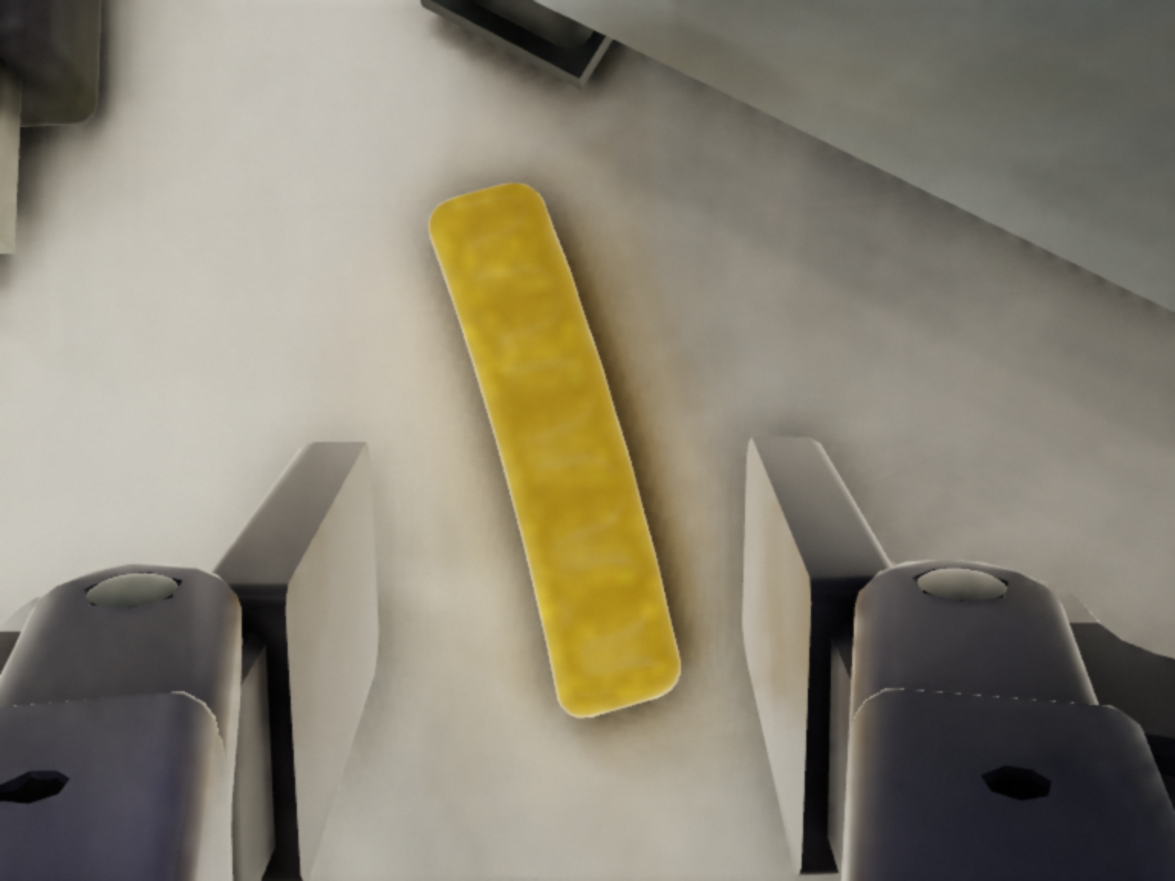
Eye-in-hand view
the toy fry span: 5.2 cm
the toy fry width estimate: 1.2 cm
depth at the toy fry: 12.9 cm
